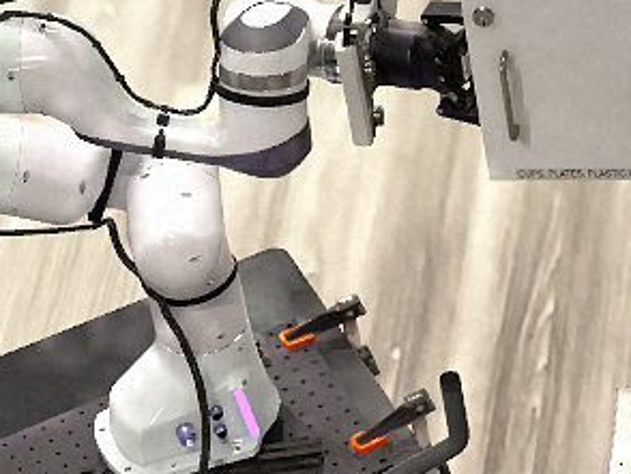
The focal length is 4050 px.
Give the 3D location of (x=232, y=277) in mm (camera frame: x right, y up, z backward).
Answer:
(-95, -47, -4667)

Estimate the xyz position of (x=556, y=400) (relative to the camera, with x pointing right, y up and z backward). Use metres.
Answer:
(0.360, -0.243, -6.044)

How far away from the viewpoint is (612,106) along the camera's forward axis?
4.286 metres

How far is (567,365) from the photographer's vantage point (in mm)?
6097

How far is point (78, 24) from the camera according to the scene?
172.82 inches

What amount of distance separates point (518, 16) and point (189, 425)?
0.781 metres

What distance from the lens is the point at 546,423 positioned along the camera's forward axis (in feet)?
19.712

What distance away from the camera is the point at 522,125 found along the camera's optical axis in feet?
14.187

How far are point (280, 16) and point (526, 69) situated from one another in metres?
0.288

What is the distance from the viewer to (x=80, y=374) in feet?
16.418

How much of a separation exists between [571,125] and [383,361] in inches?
74.25

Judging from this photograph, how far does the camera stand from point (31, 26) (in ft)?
14.337

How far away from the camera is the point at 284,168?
14.438 ft

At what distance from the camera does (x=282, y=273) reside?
5.089 m

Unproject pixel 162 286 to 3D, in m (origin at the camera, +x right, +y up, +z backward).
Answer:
(-0.173, -0.056, -4.558)
